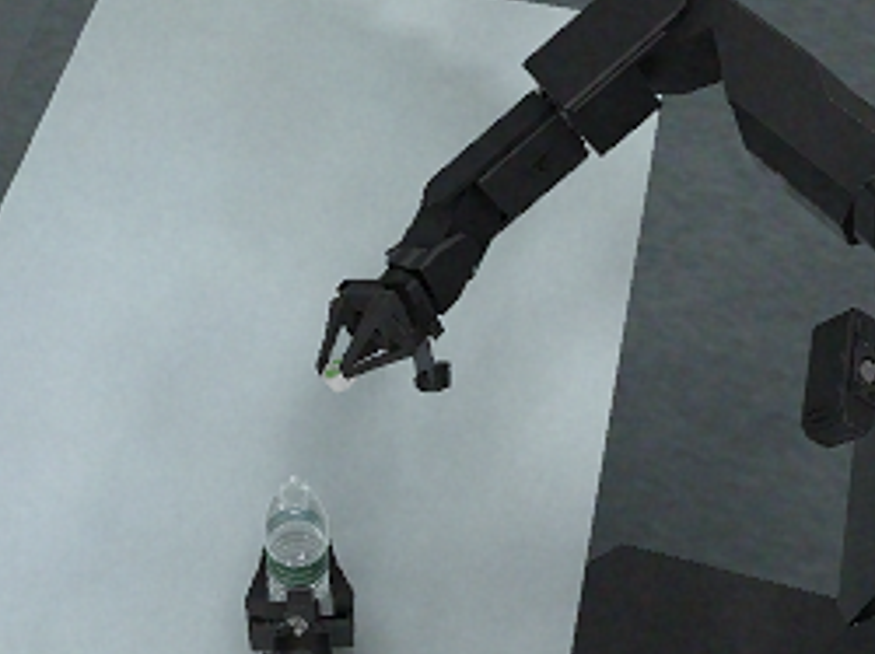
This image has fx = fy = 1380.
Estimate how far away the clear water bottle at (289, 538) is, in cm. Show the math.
True size ≈ 6.1 cm
Edges: (262, 538), (329, 538)
Size in the image = 329 - 262 = 67 px
Depth = focal length · true size / size in the image = 1380 · 6.1 / 67 = 125.6 cm
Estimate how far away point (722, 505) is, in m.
2.215
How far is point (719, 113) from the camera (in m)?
2.635
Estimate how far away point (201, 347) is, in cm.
156.7
